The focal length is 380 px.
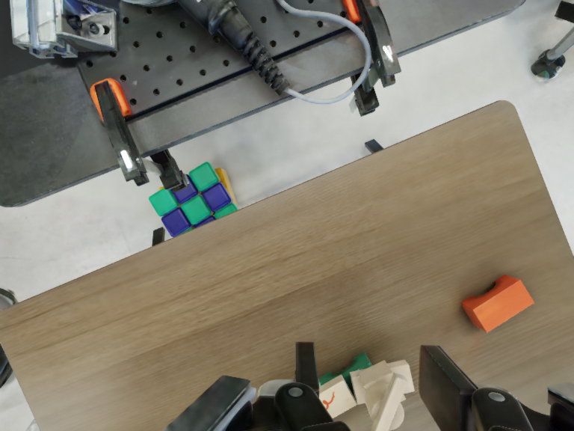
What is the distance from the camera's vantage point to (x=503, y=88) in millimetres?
1111

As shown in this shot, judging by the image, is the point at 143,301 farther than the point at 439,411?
Yes

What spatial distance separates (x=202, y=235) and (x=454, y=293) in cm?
29.0

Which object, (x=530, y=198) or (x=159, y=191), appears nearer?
(x=530, y=198)

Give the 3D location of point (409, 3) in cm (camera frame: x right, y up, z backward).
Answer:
(12.7, 22.0, -39.7)

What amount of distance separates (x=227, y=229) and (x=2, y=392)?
1182 mm

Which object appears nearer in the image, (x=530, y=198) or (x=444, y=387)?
(x=444, y=387)

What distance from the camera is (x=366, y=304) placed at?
430mm

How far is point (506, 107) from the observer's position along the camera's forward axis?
16.69 inches

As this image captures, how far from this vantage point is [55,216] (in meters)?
1.124

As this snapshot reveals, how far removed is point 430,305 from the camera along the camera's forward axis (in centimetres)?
43.1

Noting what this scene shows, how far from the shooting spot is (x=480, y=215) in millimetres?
428

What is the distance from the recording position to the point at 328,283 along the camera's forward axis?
0.429m

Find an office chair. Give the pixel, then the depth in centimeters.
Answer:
(548, 59), 103.6 centimeters

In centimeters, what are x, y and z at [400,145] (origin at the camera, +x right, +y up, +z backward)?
(12.5, 7.7, -42.5)

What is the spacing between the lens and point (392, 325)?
0.432 m

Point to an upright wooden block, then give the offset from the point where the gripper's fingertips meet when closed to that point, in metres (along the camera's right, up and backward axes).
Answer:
[378, 389], offset (0.051, -0.096, -0.188)

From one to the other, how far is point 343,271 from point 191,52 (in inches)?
11.00

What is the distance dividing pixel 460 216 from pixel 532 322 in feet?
0.477
